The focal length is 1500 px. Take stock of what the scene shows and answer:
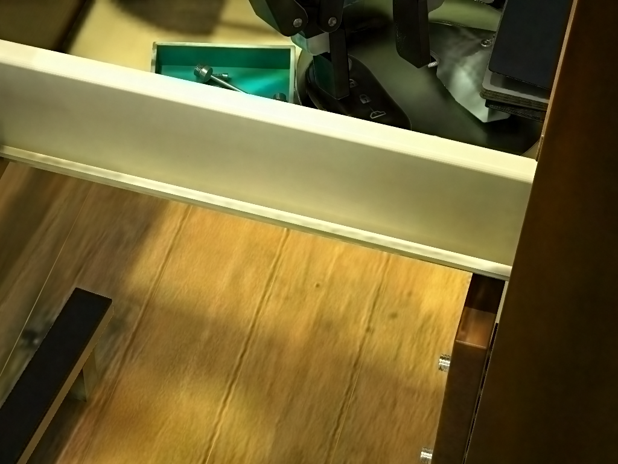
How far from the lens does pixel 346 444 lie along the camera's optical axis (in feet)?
5.80

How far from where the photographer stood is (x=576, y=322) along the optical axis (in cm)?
64.3

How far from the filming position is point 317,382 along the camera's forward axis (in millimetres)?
1820

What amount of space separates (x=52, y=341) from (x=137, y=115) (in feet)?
3.48

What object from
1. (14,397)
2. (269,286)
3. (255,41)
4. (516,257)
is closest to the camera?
(516,257)

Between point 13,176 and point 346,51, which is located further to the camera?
point 13,176

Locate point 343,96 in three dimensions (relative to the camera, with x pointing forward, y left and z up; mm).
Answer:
(714, -16, 64)

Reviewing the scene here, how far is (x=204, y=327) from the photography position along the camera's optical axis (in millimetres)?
1864

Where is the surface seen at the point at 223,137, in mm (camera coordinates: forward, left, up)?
(668, 38, 42)

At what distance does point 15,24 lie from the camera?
0.70 metres

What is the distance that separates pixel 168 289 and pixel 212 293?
0.06 metres

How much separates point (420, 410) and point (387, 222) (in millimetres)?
1144

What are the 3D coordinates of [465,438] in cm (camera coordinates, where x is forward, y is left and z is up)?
(75.7, -7.9, -10.4)

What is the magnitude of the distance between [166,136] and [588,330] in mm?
205

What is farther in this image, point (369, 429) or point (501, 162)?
point (369, 429)

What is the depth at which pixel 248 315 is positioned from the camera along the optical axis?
6.161 ft

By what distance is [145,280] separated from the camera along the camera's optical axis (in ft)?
6.25

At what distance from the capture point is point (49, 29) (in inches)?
29.64

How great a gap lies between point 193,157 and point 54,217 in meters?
1.31

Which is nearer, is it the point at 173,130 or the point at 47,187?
the point at 173,130

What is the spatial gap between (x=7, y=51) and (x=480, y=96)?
234 millimetres

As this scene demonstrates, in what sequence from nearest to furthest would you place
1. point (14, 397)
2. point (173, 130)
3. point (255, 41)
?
point (173, 130), point (255, 41), point (14, 397)

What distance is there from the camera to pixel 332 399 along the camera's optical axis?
1807mm
